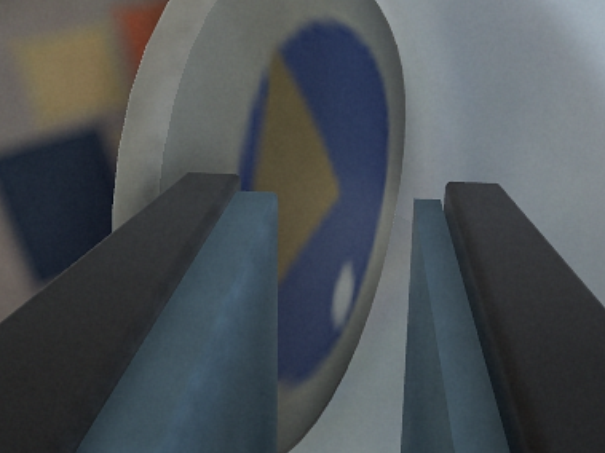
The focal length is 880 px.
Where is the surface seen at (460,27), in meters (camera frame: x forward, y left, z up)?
(0.102, -0.019, 0.023)

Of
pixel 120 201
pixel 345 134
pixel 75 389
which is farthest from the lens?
pixel 345 134

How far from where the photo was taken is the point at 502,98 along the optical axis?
0.103m

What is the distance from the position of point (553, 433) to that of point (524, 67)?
2.79 inches

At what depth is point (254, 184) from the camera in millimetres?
92

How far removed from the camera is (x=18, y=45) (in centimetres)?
10.5

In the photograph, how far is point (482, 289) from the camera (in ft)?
0.144

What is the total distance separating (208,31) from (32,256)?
0.045 metres

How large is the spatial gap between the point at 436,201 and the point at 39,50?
0.061 metres

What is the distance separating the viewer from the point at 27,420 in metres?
0.031

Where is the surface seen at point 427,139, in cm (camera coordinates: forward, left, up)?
(12.9, -1.8, 1.3)

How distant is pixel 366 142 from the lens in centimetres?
11.8

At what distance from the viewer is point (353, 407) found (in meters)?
0.118

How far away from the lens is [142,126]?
0.250ft

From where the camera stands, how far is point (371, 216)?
0.124 metres

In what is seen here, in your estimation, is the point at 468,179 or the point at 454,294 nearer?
the point at 454,294

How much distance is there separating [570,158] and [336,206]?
32 mm

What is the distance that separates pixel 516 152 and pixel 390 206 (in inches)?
1.17

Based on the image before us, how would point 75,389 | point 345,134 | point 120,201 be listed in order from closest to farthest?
point 75,389
point 120,201
point 345,134

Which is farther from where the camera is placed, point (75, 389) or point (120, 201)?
point (120, 201)

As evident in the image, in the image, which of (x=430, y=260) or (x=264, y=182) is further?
(x=264, y=182)

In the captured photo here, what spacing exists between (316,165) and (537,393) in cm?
7.4

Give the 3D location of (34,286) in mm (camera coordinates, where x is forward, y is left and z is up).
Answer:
(112, 33, -8)
